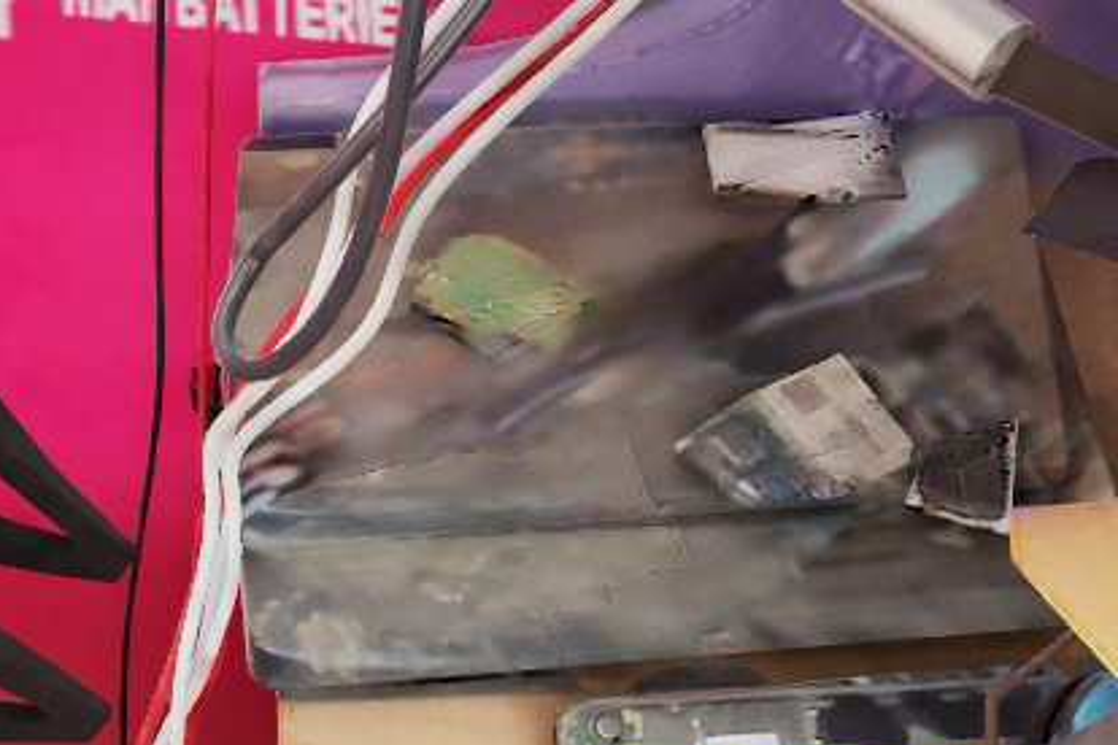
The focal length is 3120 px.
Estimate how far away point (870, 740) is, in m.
0.888
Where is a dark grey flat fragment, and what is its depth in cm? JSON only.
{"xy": [984, 489], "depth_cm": 90.7}
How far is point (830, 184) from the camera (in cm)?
98.9
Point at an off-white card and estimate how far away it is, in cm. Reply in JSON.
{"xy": [808, 149], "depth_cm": 100.0}
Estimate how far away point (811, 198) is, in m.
0.986
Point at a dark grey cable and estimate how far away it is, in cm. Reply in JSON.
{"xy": [409, 85], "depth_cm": 64.7}
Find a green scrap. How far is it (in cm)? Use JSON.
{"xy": [498, 317], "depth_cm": 95.1}
